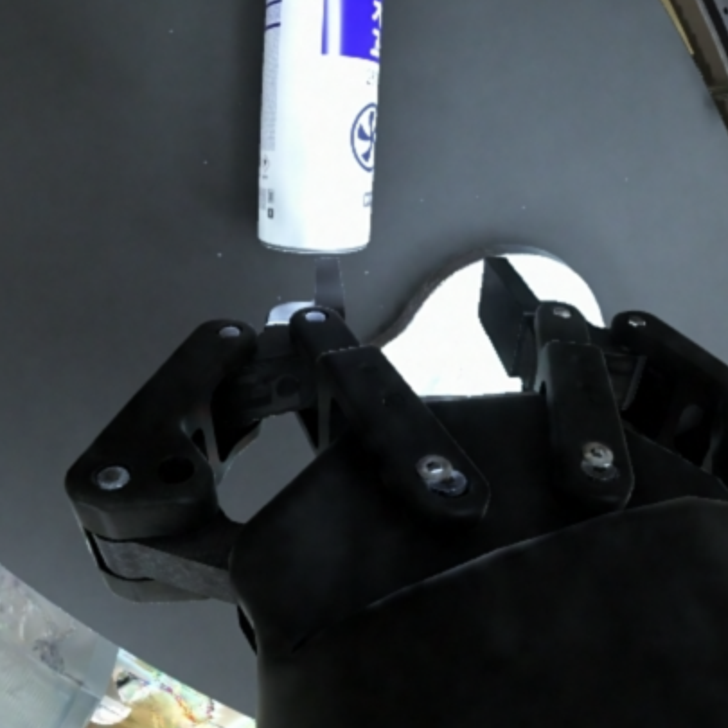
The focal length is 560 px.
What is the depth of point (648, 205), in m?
0.356
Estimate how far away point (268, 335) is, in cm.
12.7
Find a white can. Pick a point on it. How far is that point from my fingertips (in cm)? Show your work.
Where the fingertips would meet: at (408, 282), depth ≈ 17.3 cm
White can: at (326, 146), depth ≈ 25.9 cm
Forward = object depth - fingertip depth = 25.9 - 17.3 = 8.6 cm
Right of the fingertips ≈ -2.8 cm
Down from the fingertips ≈ -7.1 cm
Straight-line distance = √(forward² + right² + down²) = √(8.6² + (-2.8)² + (-7.1)²) = 11.5 cm
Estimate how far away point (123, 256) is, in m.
0.321
